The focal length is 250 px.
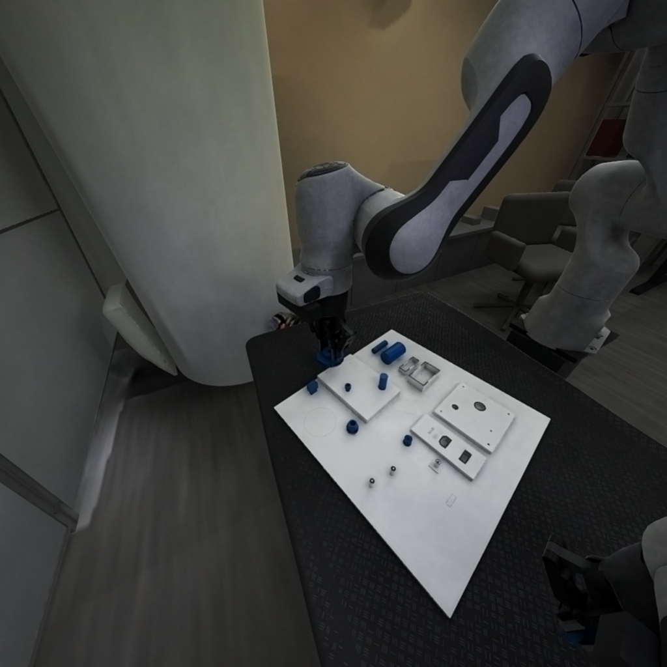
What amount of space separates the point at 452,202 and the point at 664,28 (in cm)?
29.2

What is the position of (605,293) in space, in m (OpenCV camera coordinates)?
(0.587, -0.086, 0.545)

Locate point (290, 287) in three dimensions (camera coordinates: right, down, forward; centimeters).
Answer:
(-6.7, -7.1, 39.2)

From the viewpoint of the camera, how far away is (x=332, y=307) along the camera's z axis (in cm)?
43.8

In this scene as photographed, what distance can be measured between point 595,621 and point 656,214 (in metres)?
0.601

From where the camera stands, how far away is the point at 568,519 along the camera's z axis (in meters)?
0.368

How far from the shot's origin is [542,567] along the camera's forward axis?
0.328m

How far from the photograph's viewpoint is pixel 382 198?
0.332 metres

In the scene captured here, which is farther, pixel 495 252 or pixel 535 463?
pixel 495 252

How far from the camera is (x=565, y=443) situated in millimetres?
456

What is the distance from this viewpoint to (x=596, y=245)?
0.527 meters

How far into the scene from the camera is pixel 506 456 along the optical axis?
1.418 ft

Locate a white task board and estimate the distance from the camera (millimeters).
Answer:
(389, 482), 403 millimeters

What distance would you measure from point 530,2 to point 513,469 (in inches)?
23.09

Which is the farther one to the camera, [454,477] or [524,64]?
[454,477]

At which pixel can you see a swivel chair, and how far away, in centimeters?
[510, 221], 178.9 centimeters

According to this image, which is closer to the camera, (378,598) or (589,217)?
(378,598)

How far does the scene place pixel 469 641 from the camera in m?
0.281

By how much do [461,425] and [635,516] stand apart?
247 millimetres
